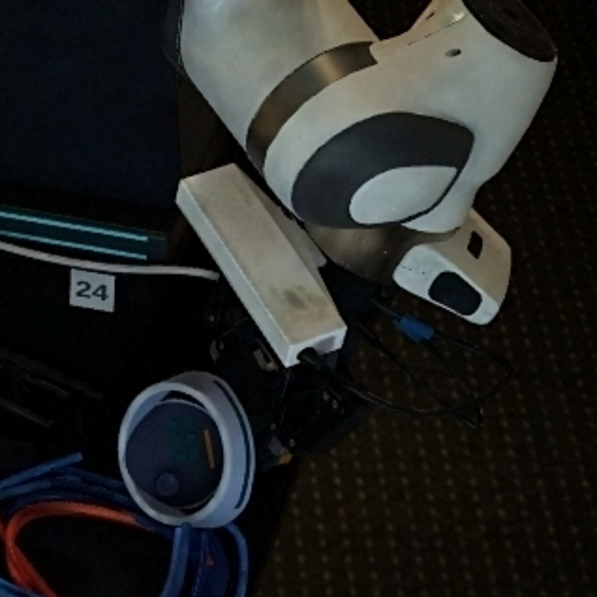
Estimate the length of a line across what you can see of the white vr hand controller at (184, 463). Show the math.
Actual size ≈ 9.6 cm
Edges: (169, 525), (207, 372)
Size in the image = √((207 - 169)² + (525 - 372)²) = 158 px
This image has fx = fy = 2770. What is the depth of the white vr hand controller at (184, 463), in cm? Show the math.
Distance = focal length × actual size / size in the image = 2770 × 9.6 / 158 = 168.3 cm
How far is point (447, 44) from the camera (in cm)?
150.0
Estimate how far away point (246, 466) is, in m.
1.660
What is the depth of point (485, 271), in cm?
161.4
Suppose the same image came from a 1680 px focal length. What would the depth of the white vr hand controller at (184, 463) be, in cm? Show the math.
Distance = focal length × actual size / size in the image = 1680 × 9.6 / 158 = 102.1 cm
